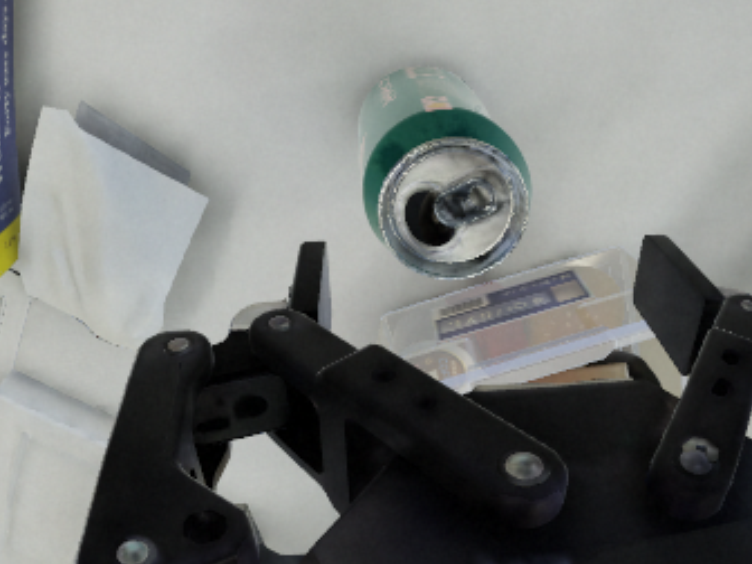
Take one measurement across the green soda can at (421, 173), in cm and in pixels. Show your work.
Physical span ≈ 6.1 cm
Edge pixels: (360, 173), (530, 173)
Apparent span = 530 - 360 = 170 px
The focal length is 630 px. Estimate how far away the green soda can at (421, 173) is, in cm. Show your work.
Distance = focal length × physical span / apparent span = 630 × 6.1 / 170 = 22.6 cm
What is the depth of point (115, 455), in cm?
8.4
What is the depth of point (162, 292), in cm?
31.6
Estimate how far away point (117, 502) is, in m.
0.076
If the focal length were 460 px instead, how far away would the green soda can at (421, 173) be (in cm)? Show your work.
Distance = focal length × physical span / apparent span = 460 × 6.1 / 170 = 16.5 cm
